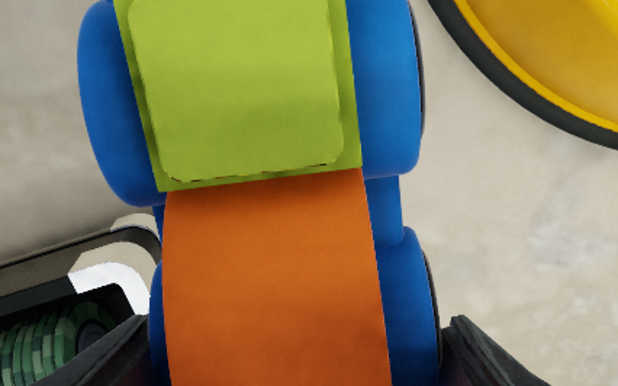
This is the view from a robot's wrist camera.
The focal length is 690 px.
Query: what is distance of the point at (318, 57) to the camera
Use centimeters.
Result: 9.6 cm.
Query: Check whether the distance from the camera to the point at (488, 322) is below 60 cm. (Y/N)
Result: Y.
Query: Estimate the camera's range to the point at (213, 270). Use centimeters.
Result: 10.2 cm.
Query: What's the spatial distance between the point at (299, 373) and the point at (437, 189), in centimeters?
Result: 13.5 cm.
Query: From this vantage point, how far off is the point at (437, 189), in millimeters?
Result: 224 mm.
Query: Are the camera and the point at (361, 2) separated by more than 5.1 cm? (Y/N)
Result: Y.
